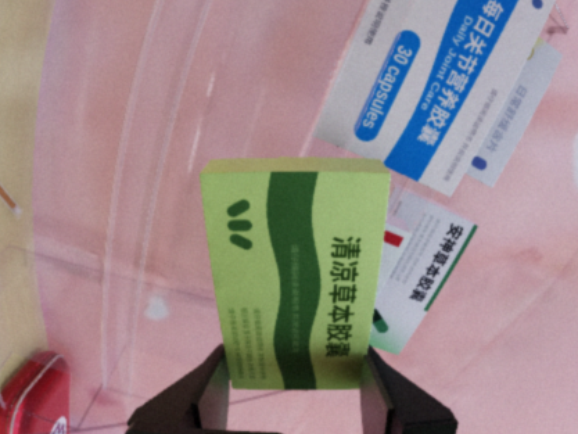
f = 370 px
### Wider than 9 cm? I mean the green pill box at (300,326). (Y/N)
N.

### From this vantage point, how far off is the green pill box at (300,326), in centimetres?
17.1

